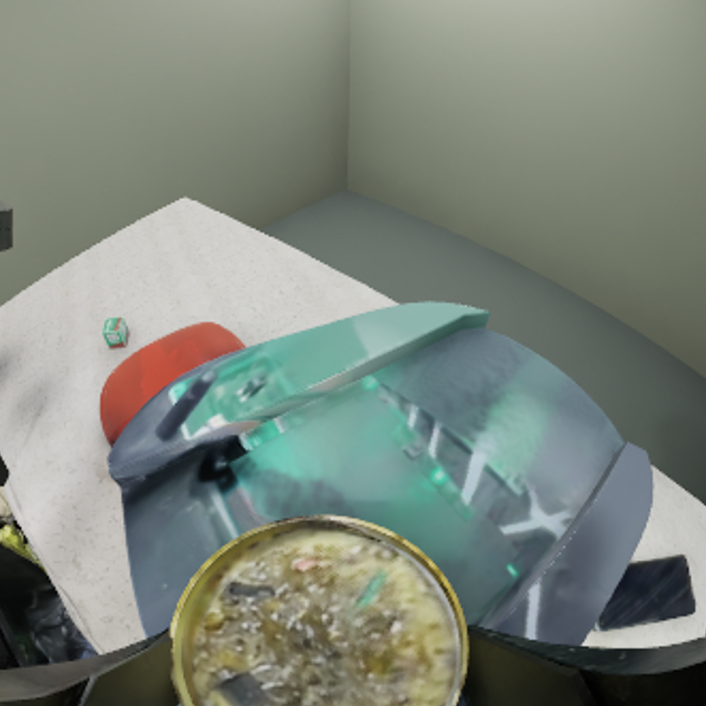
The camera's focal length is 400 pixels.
<question>Estimate depth: the point at x=508, y=658. Measure in centimeters. Tell me briefly.</question>
<answer>Depth: 6.7 centimetres.</answer>
<question>Which one is more distant from the lens: the round shallow tin located at x=303, y=628 or the point at x=114, y=585? Answer in a sentence.</question>
<answer>The point at x=114, y=585 is the more distant one.</answer>
<question>Depth reading at the point at x=485, y=316? Measure in centimeters. Tell me briefly.</question>
<answer>Around 25.3 centimetres.</answer>
